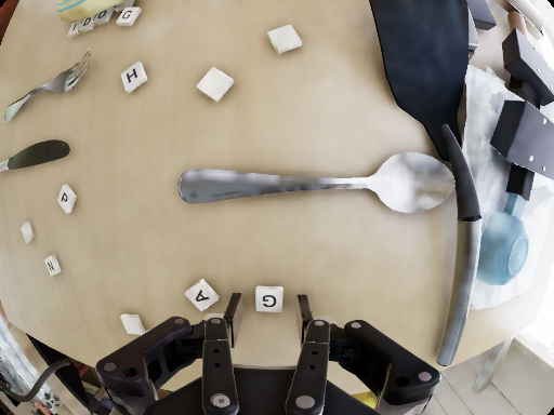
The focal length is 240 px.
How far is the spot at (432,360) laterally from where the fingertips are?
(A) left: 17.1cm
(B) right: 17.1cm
(B) right: 17.1cm
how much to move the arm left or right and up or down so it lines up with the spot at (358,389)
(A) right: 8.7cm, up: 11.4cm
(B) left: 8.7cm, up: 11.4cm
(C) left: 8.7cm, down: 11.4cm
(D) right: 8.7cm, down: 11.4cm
(D) right: 8.7cm, down: 11.4cm
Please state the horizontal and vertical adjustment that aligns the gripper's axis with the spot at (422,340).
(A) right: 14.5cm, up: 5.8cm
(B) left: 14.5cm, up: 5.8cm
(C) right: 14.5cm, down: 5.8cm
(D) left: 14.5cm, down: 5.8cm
(C) right: 14.5cm, down: 5.8cm
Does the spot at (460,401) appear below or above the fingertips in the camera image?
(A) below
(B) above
(A) below
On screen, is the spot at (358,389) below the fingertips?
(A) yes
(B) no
(A) yes
